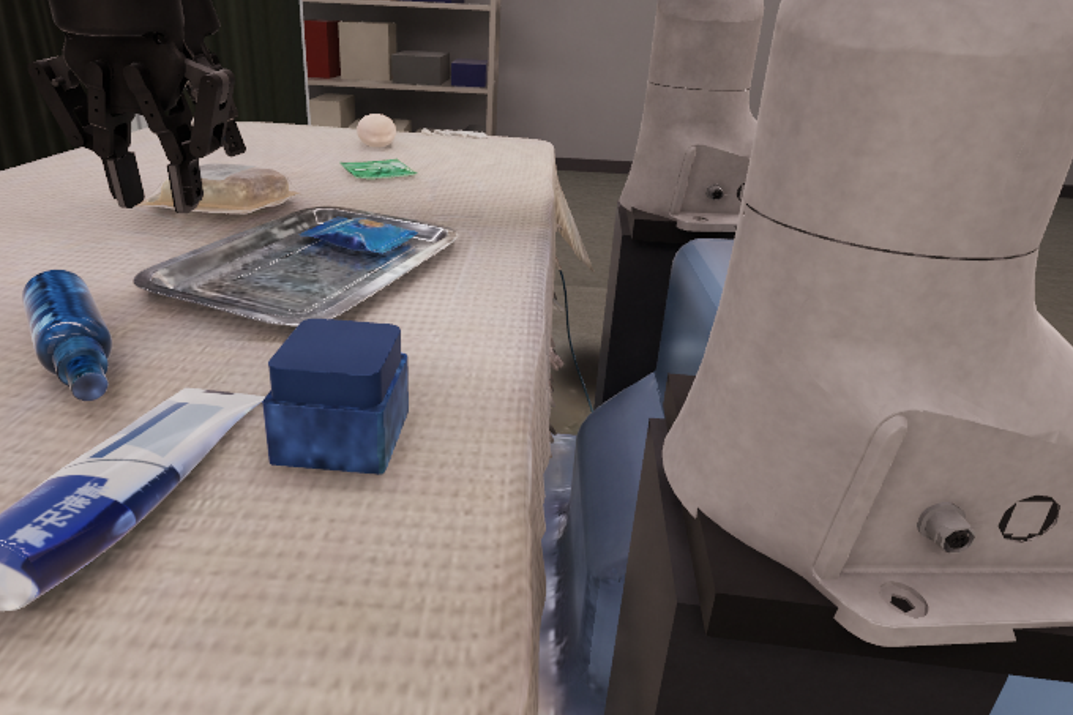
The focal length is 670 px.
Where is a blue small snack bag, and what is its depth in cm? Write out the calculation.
Position in the image: (341, 228)
Edge pixels: (308, 230), (410, 238)
Size in pixels = √((410 - 308)² + (238 - 230)²) = 102 px
Physical size ≈ 10.3 cm
Distance = focal length × physical size / size in pixels = 670 × 10.3 / 102 = 67.7 cm
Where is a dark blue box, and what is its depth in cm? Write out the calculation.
Position in the image: (344, 428)
Edge pixels: (329, 470), (342, 320)
Size in pixels = √((342 - 329)² + (470 - 320)²) = 151 px
Physical size ≈ 8.2 cm
Distance = focal length × physical size / size in pixels = 670 × 8.2 / 151 = 36.4 cm
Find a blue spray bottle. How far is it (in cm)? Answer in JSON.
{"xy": [74, 318], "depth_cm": 41.1}
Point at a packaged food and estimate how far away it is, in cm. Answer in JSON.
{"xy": [253, 185], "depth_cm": 72.8}
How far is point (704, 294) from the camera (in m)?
0.550
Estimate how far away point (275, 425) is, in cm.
34.3
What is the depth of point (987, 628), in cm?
25.1
